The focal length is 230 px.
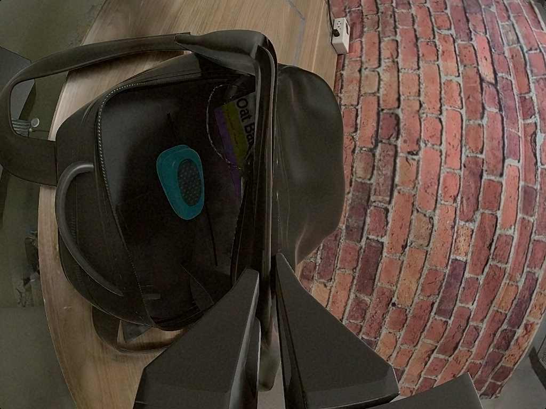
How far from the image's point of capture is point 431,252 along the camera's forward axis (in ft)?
1.856

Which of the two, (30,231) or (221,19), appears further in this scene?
(30,231)

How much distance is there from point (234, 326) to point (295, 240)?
0.314 metres

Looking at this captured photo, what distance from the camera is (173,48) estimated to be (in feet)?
0.801

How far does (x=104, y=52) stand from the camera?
0.579 ft

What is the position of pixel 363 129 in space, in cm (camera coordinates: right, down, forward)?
(29.1, -24.3, 69.1)

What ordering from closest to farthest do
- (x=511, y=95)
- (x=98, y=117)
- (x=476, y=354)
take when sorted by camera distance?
(x=98, y=117), (x=511, y=95), (x=476, y=354)

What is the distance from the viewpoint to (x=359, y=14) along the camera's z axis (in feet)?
2.271

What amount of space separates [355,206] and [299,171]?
43.2 cm

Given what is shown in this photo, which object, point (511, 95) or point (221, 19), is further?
point (511, 95)

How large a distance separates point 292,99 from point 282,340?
323 millimetres

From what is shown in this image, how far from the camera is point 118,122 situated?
192mm

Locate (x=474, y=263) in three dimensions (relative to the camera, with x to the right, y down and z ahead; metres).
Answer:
(0.587, 0.171, 0.490)

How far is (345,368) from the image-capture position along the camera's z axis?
0.036 m

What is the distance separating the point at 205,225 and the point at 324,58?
2.219 feet

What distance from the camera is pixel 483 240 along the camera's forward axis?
18.77 inches

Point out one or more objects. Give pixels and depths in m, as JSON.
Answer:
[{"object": "white power strip box", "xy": [343, 41], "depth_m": 0.670}]

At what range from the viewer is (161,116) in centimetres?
24.6
